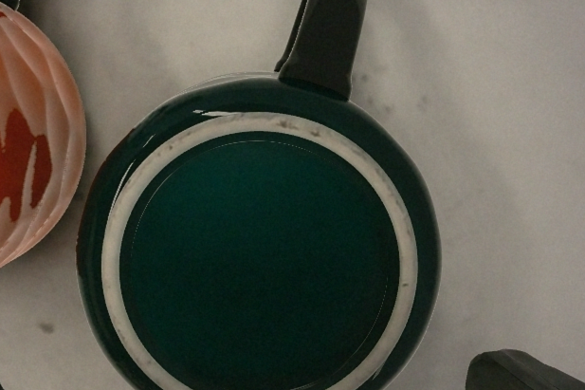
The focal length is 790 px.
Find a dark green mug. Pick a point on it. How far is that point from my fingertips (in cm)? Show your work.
Where the fingertips would meet: at (244, 355), depth ≈ 14.4 cm
Dark green mug: at (226, 183), depth ≈ 17.2 cm
Ahead = object depth - fingertip depth = 17.2 - 14.4 = 2.8 cm
Right of the fingertips ≈ -0.5 cm
Down from the fingertips ≈ -3.2 cm
Total distance = sqrt(ahead^2 + right^2 + down^2) = sqrt(2.8^2 + (-0.5)^2 + (-3.2)^2) = 4.3 cm
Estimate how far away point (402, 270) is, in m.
0.17
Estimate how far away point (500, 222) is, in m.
0.26
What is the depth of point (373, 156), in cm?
17.0
